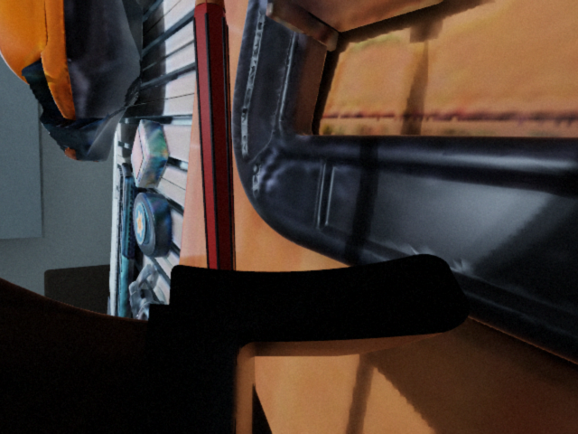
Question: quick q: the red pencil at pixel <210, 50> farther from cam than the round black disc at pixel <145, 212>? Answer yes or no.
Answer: No

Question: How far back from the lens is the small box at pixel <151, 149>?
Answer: Close to 281 millimeters.

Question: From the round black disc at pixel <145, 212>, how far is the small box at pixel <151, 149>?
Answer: About 68 millimeters.

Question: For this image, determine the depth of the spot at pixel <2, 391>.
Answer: Its depth is about 16 millimeters.

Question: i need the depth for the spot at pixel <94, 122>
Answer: 303 millimeters, roughly.

